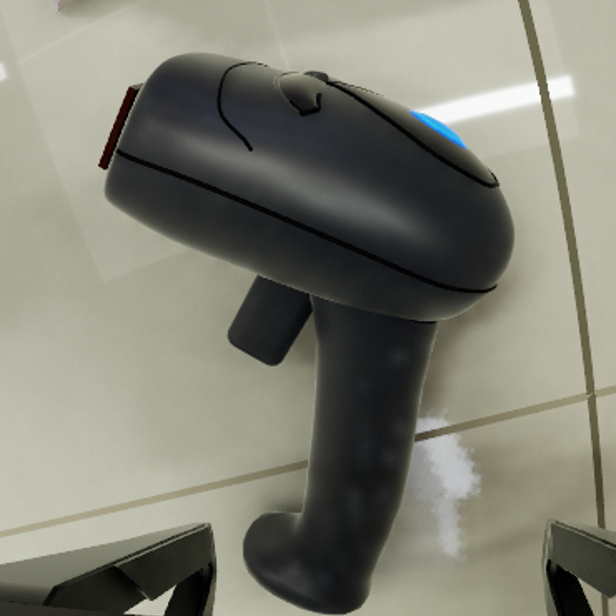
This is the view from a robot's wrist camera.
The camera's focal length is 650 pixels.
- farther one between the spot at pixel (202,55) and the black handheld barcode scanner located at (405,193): The spot at pixel (202,55).
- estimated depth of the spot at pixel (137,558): 99 mm.
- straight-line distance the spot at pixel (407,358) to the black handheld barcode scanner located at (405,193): 47 mm.
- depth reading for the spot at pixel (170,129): 130 mm.
